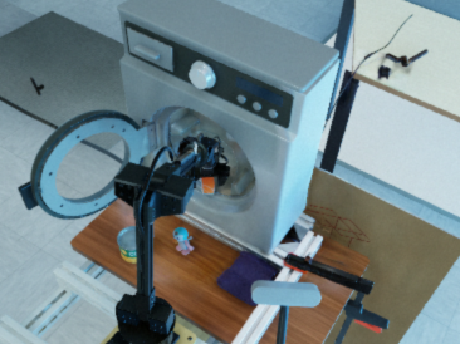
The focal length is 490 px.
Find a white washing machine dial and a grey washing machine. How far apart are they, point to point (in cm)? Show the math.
White washing machine dial: pixel (199, 79), depth: about 85.5 cm
Grey washing machine: pixel (241, 47), depth: about 83.4 cm
Difference across the image: about 9.1 cm
Depth difference = 85.5 - 83.4 = 2.1 cm
Distance = sqrt(difference across the image^2 + depth difference^2) = sqrt(9.1^2 + 2.1^2) = 9.3 cm
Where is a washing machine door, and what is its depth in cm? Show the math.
Location: (81, 168)
Edges: (49, 214), (121, 113)
Size in pixels = sqrt((121 - 49)^2 + (214 - 113)^2) = 124 px
True size: about 24.5 cm
Distance from the camera = focal length * true size / size in pixels = 490 * 24.5 / 124 = 96.8 cm
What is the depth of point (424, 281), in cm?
119.8
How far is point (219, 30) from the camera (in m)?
0.858
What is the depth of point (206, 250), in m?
1.151
